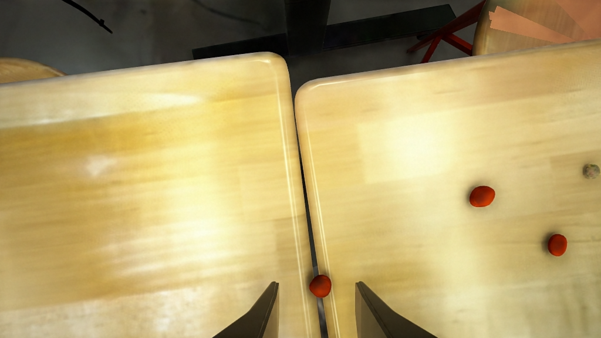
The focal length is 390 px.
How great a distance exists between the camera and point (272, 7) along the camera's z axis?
1.138 meters

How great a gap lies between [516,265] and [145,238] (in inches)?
6.30

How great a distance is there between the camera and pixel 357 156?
17.0 centimetres

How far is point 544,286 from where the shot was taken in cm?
16.9

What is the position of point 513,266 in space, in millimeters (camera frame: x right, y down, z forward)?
(92, 42, 170)

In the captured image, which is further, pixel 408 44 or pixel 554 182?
pixel 408 44

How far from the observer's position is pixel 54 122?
0.560 feet

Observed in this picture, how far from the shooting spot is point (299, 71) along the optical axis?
1.134 m

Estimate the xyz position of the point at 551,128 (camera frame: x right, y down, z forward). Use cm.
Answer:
(10.9, -1.7, 17.0)

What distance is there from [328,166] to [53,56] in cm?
124.7

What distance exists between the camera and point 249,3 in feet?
3.736

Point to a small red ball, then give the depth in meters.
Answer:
(318, 290), 0.166 meters

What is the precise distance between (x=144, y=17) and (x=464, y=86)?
3.834 feet

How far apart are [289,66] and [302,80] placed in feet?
0.181

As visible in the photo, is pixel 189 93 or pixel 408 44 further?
pixel 408 44

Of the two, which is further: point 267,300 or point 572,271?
point 572,271

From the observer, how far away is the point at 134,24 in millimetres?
1136

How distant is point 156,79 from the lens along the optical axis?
17.1cm
